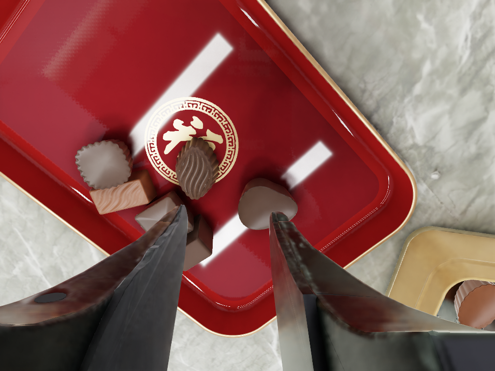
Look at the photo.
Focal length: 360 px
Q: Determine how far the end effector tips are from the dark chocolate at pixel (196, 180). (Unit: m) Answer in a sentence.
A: The distance separating the dark chocolate at pixel (196, 180) from the fingertips is 0.072 m.
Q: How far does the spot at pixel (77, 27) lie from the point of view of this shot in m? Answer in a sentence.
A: The camera sees the spot at pixel (77, 27) at a depth of 0.189 m.
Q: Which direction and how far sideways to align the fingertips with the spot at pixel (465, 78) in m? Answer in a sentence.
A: Centering the tool tip on the spot at pixel (465, 78) calls for a sideways translation of 0.130 m right.
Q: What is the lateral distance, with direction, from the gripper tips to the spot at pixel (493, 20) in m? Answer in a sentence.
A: The arm's lateral step to align the jaws with the spot at pixel (493, 20) is 0.138 m right.
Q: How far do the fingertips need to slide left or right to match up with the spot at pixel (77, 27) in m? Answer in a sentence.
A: The left/right gap between the gripper fingers and the spot at pixel (77, 27) measures 0.080 m left.
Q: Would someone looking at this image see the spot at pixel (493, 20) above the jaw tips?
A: Yes.
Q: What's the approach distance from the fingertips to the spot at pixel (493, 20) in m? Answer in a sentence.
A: Moving straight along its axis, the tool tip reaches the level of the spot at pixel (493, 20) after 0.101 m.
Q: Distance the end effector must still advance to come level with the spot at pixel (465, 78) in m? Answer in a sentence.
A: The approach depth from the fingertips to the spot at pixel (465, 78) is about 0.087 m.
